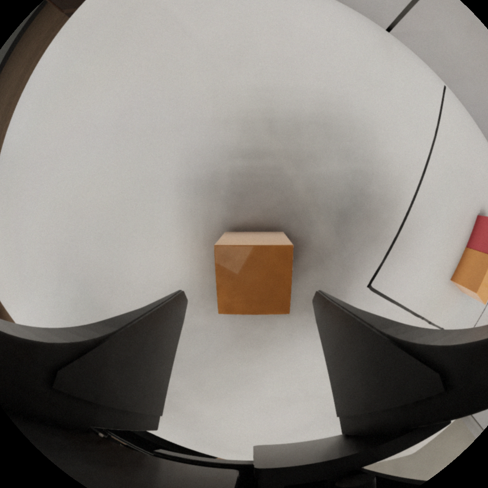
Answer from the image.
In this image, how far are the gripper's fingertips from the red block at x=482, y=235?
It's 23.8cm.
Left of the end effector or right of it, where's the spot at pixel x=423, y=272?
Looks like right.
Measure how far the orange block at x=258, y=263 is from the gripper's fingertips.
Something like 2.3cm.
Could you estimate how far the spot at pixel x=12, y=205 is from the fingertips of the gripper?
The spot at pixel x=12, y=205 is 31.3cm away.
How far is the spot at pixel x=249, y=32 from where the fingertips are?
approx 19.6cm
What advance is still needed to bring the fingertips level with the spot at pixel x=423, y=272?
Something like 2.4cm.
